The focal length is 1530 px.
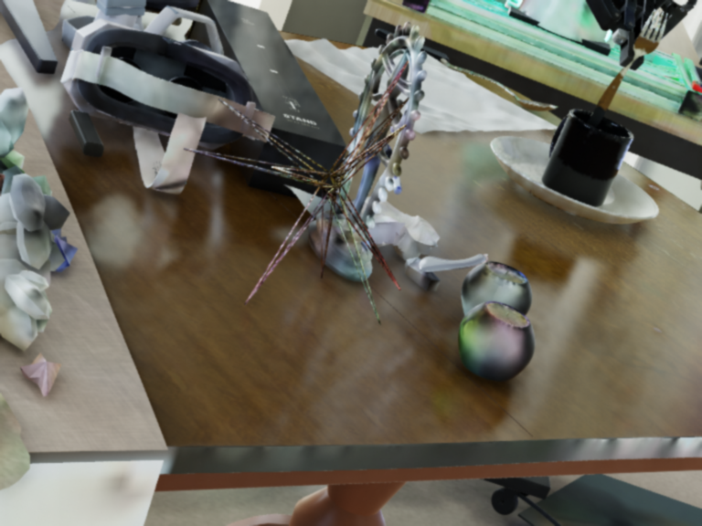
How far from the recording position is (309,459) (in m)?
1.07

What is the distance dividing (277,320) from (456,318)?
0.698 feet

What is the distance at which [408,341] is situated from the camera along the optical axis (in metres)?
1.30

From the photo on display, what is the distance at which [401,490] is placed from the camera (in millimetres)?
2751

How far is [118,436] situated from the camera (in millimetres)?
987

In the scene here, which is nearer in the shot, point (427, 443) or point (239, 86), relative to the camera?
point (427, 443)

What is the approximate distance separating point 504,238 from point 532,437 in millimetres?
468

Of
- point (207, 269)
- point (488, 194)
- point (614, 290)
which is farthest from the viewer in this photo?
point (488, 194)

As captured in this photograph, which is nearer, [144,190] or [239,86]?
[144,190]

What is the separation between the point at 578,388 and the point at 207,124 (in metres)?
0.48

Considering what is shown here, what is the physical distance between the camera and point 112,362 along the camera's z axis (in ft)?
3.53

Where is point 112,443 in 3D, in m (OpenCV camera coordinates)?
(-0.152, 0.115, 0.978)

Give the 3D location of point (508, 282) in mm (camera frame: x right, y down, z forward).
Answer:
(140, 17, 1357)

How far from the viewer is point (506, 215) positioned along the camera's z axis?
1.73 m

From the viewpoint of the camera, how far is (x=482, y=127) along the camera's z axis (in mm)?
2026

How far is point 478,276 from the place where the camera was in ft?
4.48

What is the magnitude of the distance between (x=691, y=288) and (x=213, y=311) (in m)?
0.71

